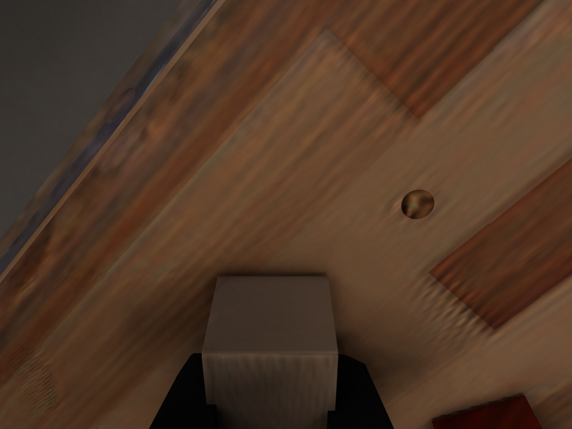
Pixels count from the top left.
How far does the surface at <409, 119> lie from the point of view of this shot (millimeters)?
about 116mm

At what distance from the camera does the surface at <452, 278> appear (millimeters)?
about 135mm

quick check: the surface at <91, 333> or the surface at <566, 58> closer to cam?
the surface at <566, 58>

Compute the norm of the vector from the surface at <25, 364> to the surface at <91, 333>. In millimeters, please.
about 24mm

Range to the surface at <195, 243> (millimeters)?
about 131mm

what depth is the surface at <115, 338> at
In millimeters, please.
about 145mm

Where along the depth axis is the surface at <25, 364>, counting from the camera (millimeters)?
about 150mm

